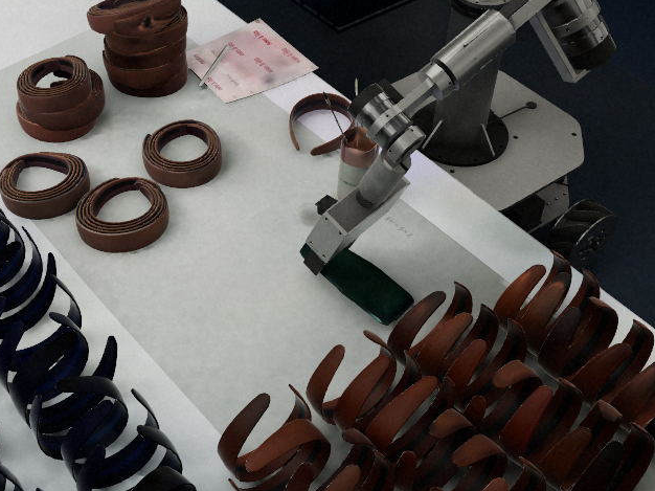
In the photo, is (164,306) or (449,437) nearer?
(449,437)

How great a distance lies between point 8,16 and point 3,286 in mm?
773

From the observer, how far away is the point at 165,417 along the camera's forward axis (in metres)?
1.22

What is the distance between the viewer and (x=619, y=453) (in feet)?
3.48

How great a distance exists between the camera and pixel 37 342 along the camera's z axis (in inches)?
50.91

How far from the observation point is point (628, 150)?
9.230ft

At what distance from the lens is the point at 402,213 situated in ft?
4.96

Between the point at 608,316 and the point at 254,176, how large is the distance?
24.31 inches

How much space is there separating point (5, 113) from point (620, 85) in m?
2.10

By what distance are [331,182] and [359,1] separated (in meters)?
1.79

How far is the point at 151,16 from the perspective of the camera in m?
1.61

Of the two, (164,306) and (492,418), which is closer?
(492,418)

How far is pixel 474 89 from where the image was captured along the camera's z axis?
7.092 ft

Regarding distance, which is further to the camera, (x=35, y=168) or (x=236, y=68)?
(x=236, y=68)

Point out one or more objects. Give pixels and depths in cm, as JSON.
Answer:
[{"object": "dark green pouch", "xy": [340, 271], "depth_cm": 137.2}, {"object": "brown coiled band", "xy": [71, 201], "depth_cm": 146.9}]

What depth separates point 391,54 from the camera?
3.12 metres

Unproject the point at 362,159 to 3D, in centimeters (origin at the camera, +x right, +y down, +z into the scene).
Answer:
(5.4, -13.4, 143.7)

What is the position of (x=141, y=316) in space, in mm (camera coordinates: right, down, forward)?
(-275, 105, 1336)
